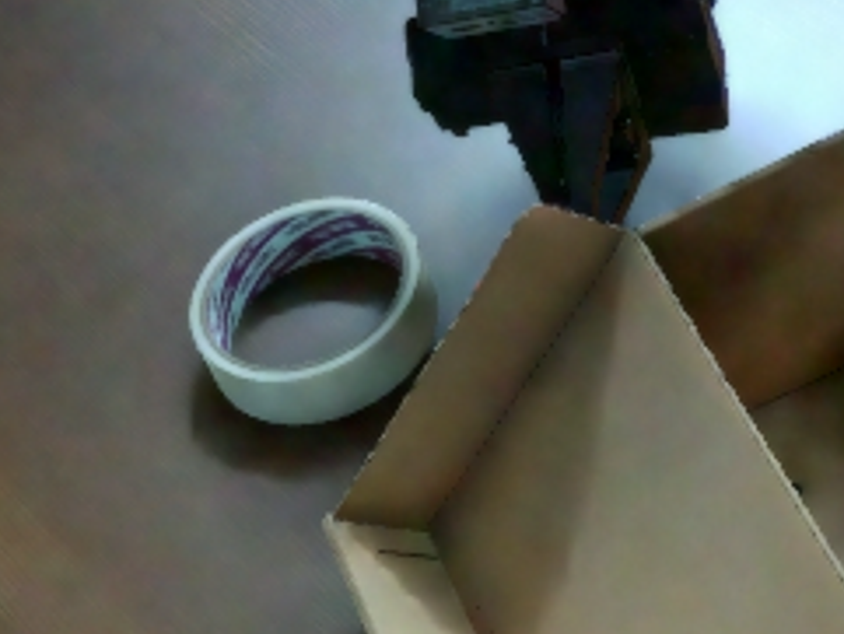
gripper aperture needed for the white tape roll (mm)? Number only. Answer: 87
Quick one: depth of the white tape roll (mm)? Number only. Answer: 829
